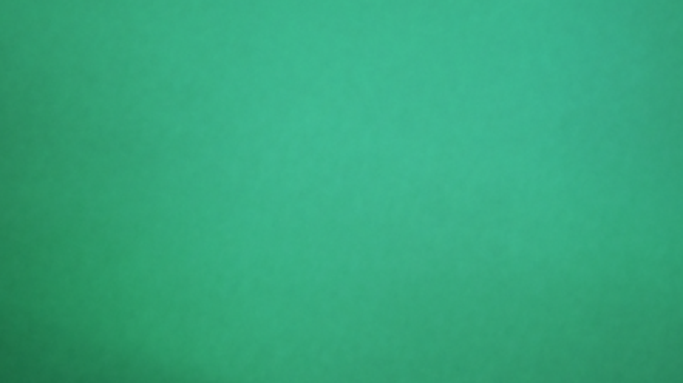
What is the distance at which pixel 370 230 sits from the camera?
268mm

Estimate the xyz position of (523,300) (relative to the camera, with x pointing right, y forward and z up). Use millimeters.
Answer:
(52, 270, -31)

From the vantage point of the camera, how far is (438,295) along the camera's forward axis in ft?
0.880

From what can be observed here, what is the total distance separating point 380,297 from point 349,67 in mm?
66

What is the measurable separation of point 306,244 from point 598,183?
86 mm

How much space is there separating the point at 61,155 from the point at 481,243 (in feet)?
0.395

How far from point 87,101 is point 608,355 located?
16.4 cm

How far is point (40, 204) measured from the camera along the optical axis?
26.1cm

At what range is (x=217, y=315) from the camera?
26.3cm

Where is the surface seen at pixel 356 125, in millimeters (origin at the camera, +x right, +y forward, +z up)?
(4, 269, 19)

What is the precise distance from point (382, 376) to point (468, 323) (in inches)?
1.12

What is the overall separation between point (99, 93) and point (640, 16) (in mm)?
158

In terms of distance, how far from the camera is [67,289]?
261 millimetres

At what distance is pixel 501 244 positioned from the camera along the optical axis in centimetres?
27.0

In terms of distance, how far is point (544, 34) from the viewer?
0.274m

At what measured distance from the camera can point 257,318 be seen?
0.264 meters

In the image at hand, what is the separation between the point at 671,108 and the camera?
27.6 cm

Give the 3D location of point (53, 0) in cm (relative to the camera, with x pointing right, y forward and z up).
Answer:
(-8.1, 26.4, 5.4)
